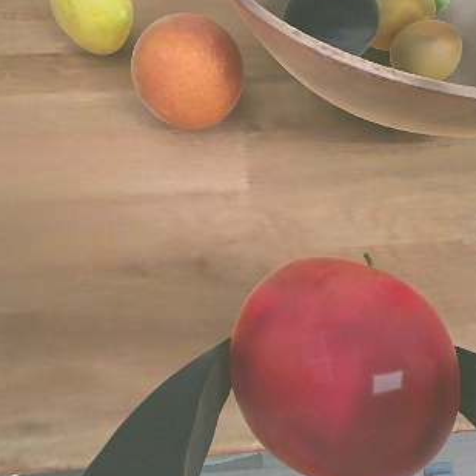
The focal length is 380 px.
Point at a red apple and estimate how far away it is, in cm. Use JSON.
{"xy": [356, 381], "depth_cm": 10.2}
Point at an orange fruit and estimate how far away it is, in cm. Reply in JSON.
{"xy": [188, 63], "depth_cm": 23.6}
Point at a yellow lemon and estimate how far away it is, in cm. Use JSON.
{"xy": [83, 17], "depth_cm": 29.5}
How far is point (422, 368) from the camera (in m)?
0.11
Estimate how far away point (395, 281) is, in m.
0.13
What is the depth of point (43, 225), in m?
0.25
